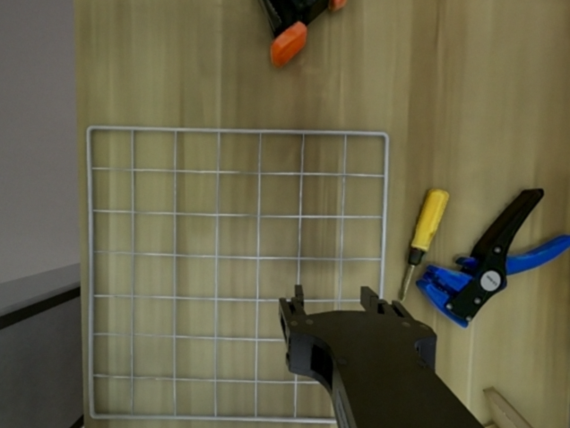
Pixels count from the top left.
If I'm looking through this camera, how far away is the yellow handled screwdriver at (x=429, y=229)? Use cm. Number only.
21.0
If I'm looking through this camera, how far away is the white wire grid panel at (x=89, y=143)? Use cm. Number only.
21.8
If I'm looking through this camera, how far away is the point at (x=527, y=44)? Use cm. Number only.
22.1
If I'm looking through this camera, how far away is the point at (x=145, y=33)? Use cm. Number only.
22.0
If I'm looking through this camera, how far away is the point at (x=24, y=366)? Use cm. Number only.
23.2
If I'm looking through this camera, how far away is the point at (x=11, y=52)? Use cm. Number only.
94.2
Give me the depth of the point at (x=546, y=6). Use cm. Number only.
22.0
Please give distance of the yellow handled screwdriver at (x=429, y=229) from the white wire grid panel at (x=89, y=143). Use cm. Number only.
39.7
